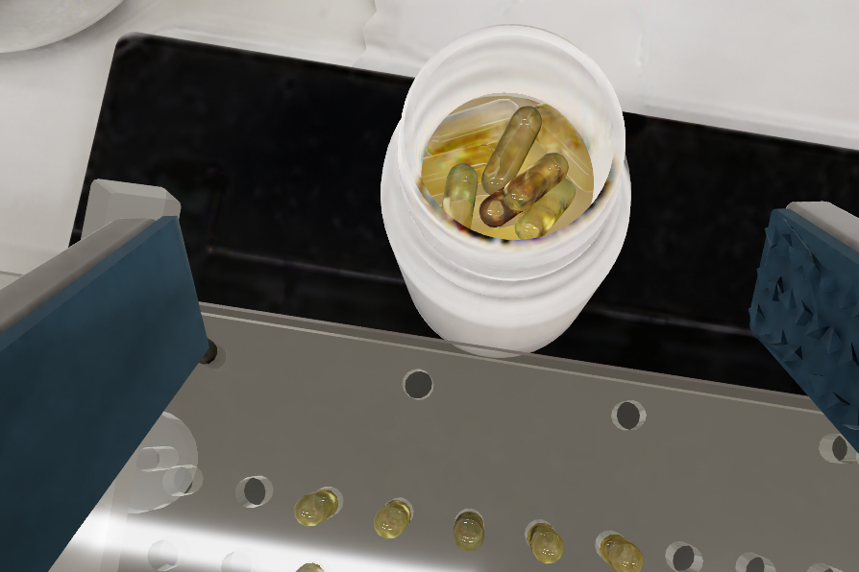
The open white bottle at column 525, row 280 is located 28 mm from the end effector's fingertips.
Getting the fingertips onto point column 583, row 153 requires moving 22 mm to the right, 8 mm up and 46 mm forward.
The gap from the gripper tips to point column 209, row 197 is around 119 mm.
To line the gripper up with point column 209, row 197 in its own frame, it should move 71 mm to the left and 13 mm down.
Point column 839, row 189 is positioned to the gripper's right.
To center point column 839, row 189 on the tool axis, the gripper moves 103 mm to the right and 12 mm down.
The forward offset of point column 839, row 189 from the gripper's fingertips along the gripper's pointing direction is 94 mm.
